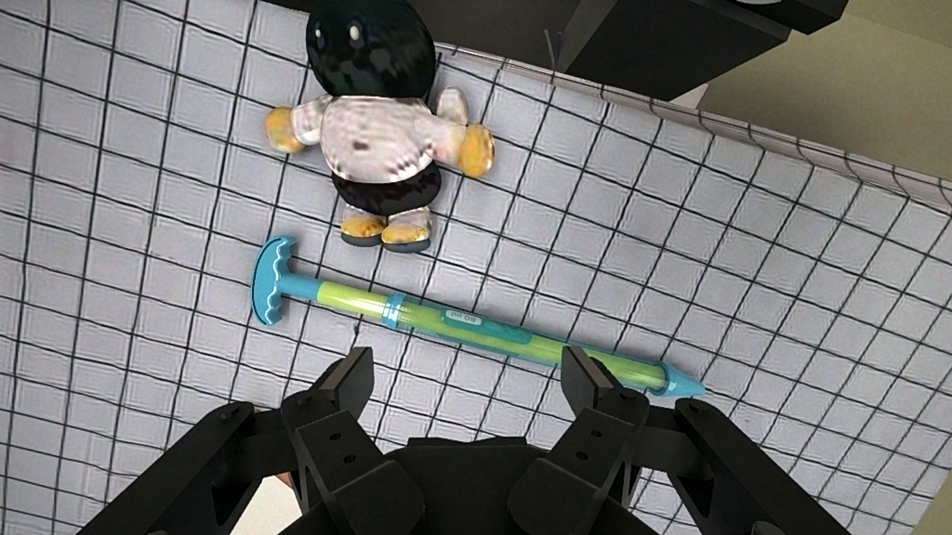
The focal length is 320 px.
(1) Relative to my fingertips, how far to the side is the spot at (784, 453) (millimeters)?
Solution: right: 336
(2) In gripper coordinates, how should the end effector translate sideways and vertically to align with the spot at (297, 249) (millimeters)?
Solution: left: 153, up: 36
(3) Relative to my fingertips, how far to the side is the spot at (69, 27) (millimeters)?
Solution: left: 308
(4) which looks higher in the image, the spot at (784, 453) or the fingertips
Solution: the fingertips
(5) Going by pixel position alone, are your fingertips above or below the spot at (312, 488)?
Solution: above
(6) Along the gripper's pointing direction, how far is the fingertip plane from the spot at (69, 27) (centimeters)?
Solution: 14.1
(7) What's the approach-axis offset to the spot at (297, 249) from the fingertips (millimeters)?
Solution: 145
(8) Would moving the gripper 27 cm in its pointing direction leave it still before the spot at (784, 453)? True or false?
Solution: false
